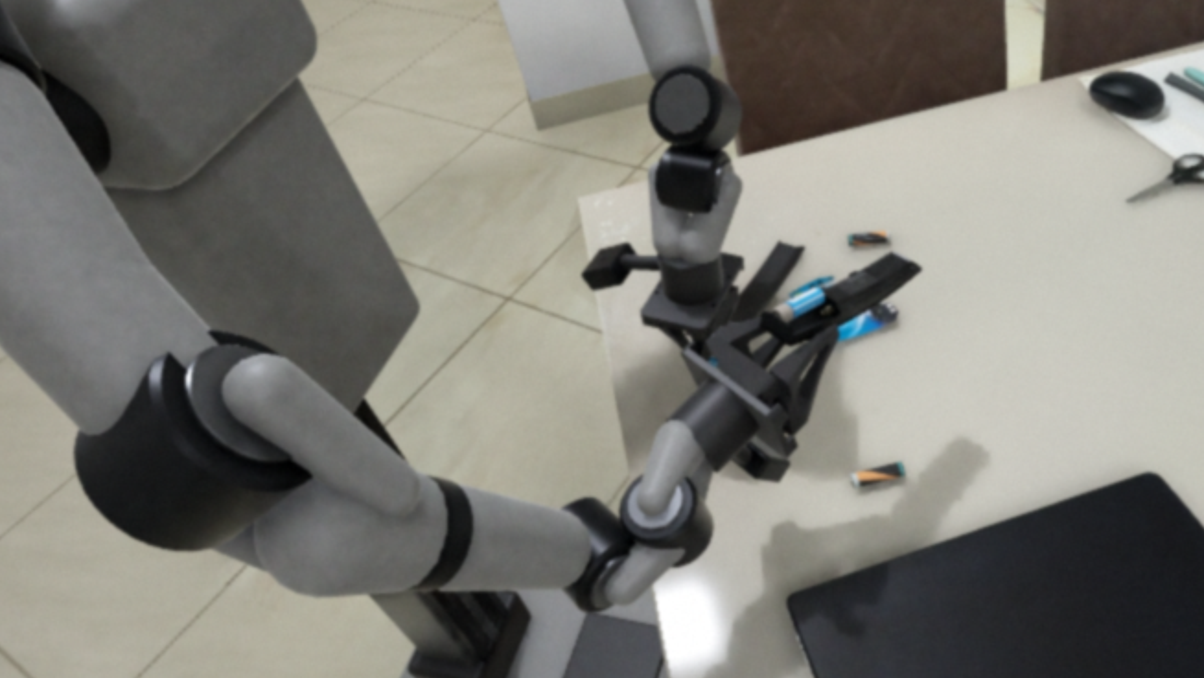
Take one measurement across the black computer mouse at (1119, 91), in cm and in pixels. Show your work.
True size ≈ 9.5 cm
Edges: (1091, 82), (1163, 105)
Size in pixels = √((1163 − 1091)² + (105 − 82)²) = 76 px
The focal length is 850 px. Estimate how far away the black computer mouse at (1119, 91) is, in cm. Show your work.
Depth = focal length × true size / size in pixels = 850 × 9.5 / 76 = 106.2 cm
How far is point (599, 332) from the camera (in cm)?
214.9
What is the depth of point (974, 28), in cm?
124.4
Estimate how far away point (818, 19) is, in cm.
120.2
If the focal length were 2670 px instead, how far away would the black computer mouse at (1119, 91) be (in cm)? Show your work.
Depth = focal length × true size / size in pixels = 2670 × 9.5 / 76 = 333.8 cm
